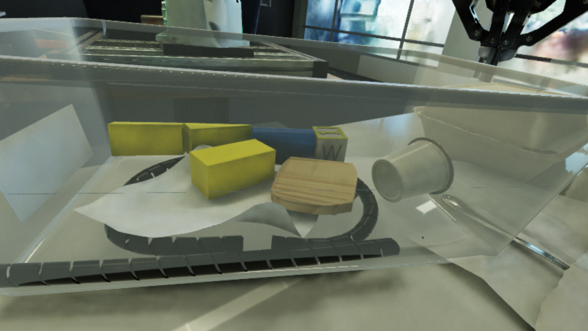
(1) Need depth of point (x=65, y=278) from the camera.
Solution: That's 13.1 cm.
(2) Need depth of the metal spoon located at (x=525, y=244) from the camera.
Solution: That's 19.4 cm.
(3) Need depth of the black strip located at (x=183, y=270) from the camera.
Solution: That's 13.9 cm.
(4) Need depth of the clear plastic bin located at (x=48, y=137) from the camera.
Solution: That's 9.0 cm.
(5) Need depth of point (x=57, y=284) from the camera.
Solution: That's 13.2 cm.
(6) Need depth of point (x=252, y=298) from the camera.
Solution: That's 14.9 cm.
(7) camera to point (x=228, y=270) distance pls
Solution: Somewhere near 14.4 cm.
